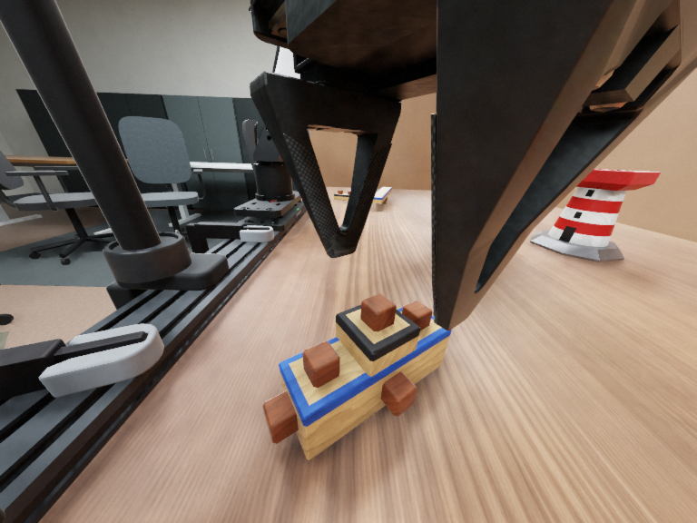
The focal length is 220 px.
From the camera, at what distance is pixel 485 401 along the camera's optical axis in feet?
0.415

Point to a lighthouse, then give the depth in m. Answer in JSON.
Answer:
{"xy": [584, 234], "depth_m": 0.322}

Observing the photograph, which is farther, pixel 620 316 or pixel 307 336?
pixel 620 316

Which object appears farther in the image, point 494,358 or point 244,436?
point 494,358

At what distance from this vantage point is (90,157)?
0.142m

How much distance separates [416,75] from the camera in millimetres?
82

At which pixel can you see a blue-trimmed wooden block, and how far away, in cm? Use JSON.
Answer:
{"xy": [323, 373], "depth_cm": 9.5}

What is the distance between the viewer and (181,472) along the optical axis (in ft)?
0.311

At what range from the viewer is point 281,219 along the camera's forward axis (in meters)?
0.368

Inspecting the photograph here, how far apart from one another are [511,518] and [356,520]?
0.196 feet

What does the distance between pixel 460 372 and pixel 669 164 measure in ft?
2.273

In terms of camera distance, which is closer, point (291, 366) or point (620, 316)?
point (291, 366)

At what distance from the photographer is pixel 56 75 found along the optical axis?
0.411 ft

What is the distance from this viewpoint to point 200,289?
187mm

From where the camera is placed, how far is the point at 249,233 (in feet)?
0.945

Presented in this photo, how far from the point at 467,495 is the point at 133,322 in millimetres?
212

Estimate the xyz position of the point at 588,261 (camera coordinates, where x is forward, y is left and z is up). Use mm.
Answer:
(313, -338, 1)

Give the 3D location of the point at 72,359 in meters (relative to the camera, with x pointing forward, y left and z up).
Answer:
(0.107, 0.133, -0.047)

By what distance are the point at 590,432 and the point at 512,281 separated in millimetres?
168
